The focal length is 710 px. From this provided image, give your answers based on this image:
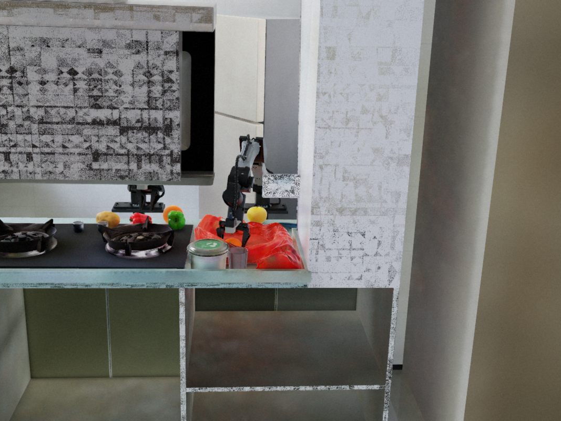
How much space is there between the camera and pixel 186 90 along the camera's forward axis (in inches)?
89.26

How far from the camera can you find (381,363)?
251.8 cm

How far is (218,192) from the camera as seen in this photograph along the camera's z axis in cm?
408.8

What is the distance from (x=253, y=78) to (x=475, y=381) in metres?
1.95

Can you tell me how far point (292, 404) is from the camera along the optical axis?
9.533 ft

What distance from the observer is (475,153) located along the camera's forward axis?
2.35m

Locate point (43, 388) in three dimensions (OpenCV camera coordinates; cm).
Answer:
(-97.6, 73.5, 297.4)

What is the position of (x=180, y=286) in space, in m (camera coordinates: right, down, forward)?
(-0.322, 0.243, 2.313)

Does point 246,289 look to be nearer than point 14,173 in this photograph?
No

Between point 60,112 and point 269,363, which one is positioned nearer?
point 60,112

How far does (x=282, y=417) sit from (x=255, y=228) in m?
0.76

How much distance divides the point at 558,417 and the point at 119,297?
1.75 metres

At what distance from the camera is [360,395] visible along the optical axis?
9.601 feet

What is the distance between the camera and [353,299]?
119.40 inches

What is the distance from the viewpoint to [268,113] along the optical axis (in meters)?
3.73

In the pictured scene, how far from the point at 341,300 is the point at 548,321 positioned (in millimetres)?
925

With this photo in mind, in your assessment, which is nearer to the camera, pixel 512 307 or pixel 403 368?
pixel 512 307
